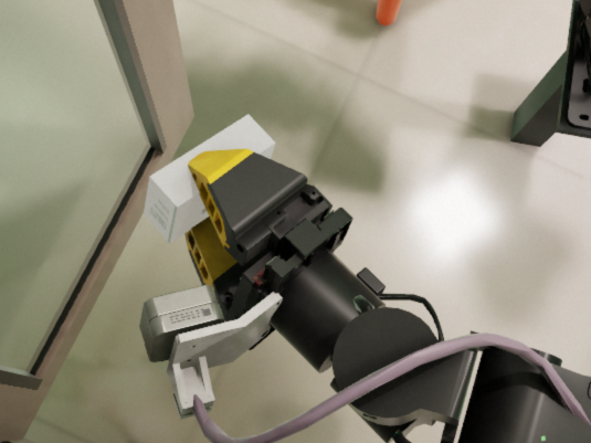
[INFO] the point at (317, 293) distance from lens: 27.9 inches.
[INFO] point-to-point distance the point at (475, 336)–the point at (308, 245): 4.7 inches.
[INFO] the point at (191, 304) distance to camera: 27.1 inches.
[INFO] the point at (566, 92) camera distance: 50.4 inches.
